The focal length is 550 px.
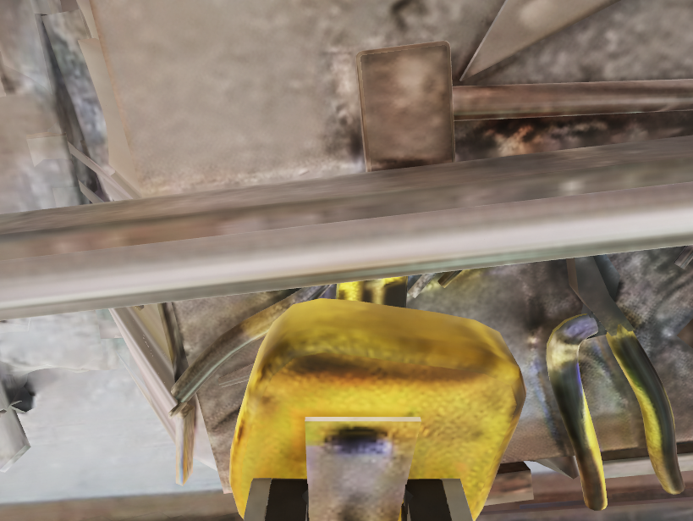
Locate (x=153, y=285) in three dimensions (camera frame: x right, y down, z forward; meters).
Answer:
(-0.062, 0.008, 0.174)

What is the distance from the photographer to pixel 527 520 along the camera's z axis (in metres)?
1.017

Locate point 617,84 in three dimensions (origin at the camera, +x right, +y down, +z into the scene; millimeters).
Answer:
(125, -81, 254)

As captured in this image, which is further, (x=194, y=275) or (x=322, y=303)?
(x=194, y=275)

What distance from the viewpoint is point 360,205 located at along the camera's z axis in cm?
20.4

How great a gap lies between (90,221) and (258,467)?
0.125 m

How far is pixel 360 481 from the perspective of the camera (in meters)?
0.137

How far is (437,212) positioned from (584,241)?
4.6 cm

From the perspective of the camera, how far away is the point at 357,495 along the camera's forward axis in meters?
0.139

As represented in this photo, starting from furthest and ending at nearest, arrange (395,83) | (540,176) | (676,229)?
(395,83) → (540,176) → (676,229)

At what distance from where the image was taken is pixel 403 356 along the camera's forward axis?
131mm

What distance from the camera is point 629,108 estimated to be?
0.257 m

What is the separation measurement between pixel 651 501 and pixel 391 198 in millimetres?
1103

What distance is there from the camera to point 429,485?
137 millimetres

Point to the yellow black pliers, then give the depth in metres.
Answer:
(596,278), 0.290 metres

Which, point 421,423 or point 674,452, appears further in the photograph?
point 674,452

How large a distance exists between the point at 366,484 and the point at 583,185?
0.134 m

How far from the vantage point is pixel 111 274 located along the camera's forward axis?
0.174 metres
